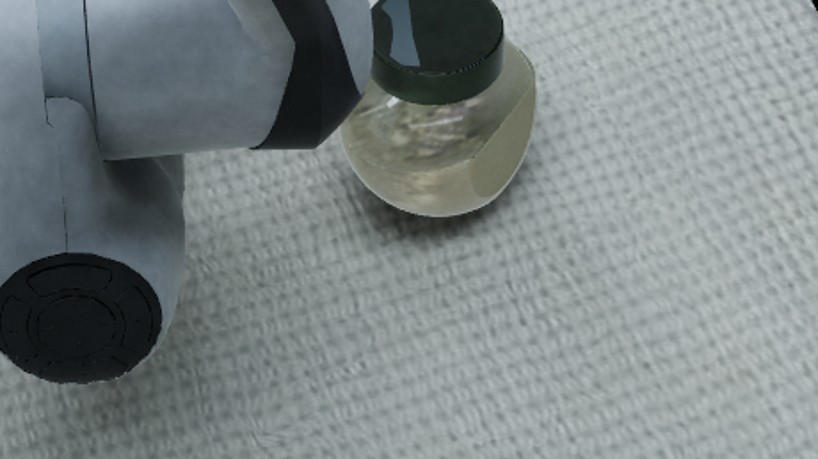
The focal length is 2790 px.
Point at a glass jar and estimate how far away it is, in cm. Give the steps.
Pixel: (470, 155)
Endpoints: (350, 165), (538, 108)
Size in pixels = √((538 − 350)² + (165 − 108)²) = 196 px
True size ≈ 9.3 cm
Depth = focal length × true size / size in pixels = 2790 × 9.3 / 196 = 132.4 cm
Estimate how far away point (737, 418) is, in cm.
123.4
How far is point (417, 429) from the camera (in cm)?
124.1
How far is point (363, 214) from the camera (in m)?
1.335
